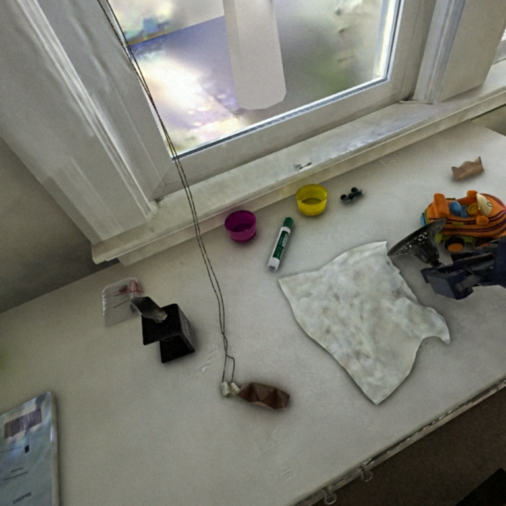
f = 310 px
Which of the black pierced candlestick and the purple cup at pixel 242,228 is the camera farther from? purple cup
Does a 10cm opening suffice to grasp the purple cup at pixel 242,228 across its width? Yes
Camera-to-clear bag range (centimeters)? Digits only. 51.4
